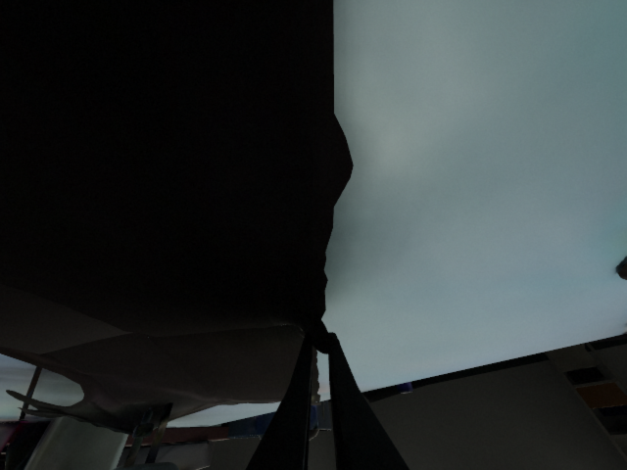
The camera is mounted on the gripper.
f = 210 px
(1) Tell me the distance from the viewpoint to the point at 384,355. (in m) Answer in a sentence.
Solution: Relative to the camera, the point at 384,355 sits at a depth of 0.23 metres.
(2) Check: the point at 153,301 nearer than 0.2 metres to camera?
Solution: Yes.
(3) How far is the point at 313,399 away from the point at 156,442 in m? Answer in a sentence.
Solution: The real-world distance between the point at 313,399 and the point at 156,442 is approximately 0.15 metres.
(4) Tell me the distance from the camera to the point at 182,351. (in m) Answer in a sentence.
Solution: Along the camera's viewing axis, the point at 182,351 is 0.14 metres out.
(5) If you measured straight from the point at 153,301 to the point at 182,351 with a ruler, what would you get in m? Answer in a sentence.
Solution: The distance separating the point at 153,301 and the point at 182,351 is roughly 0.07 metres.
